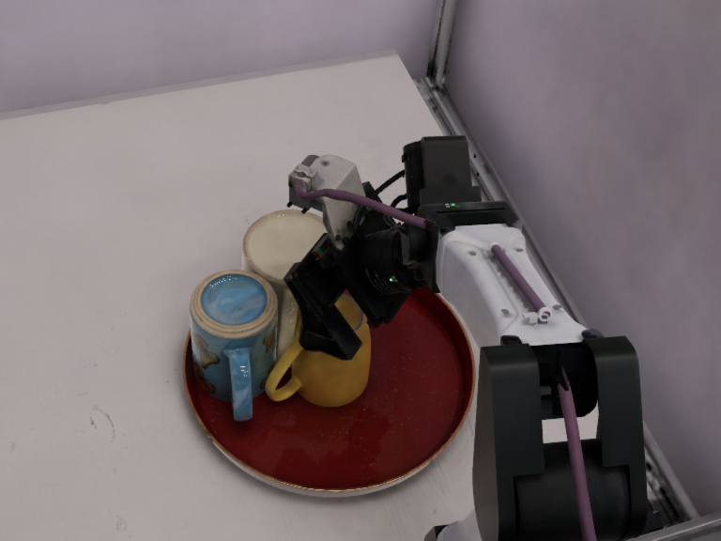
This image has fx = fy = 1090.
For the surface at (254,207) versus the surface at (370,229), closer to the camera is the surface at (370,229).
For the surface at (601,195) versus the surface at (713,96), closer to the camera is the surface at (713,96).
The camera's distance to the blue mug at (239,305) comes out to 105 cm.
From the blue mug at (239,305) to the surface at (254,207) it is 27 cm.
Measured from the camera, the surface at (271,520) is 104 cm away.
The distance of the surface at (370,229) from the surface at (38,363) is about 40 cm.
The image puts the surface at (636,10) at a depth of 105 cm.
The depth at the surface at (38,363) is 113 cm.
